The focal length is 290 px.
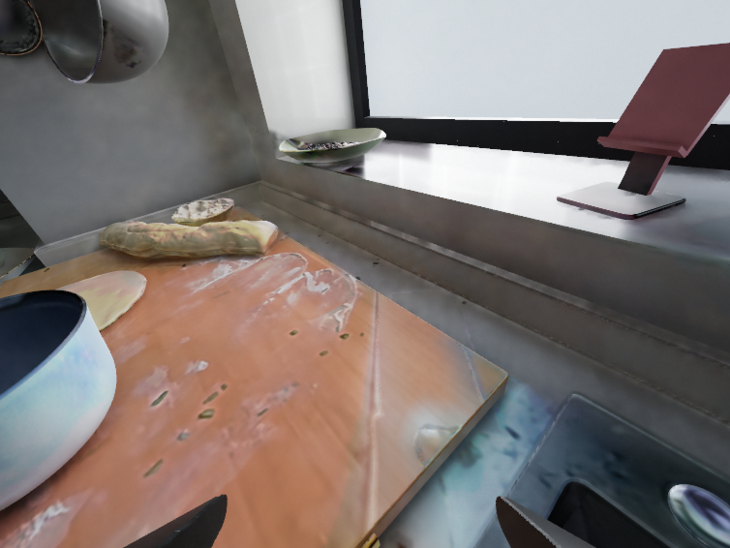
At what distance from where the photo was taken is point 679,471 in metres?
0.19

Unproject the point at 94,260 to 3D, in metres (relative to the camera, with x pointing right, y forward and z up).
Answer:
(-0.471, 0.509, 0.023)

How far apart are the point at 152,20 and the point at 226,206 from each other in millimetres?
272

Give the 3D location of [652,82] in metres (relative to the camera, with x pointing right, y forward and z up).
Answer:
(0.254, 0.260, 0.169)

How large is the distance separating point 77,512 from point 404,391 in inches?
9.17

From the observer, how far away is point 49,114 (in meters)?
0.48

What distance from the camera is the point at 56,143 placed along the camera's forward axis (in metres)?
0.50

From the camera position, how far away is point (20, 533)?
186 mm

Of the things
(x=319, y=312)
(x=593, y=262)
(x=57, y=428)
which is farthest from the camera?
(x=319, y=312)

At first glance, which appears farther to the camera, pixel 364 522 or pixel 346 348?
pixel 346 348

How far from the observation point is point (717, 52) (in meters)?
0.23

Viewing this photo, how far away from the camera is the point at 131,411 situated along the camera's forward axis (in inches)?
9.91

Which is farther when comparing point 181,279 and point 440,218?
point 181,279

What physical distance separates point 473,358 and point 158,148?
2.262ft

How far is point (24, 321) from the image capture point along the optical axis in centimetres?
26.4

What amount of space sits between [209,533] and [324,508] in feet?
0.43

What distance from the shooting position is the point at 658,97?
0.25m
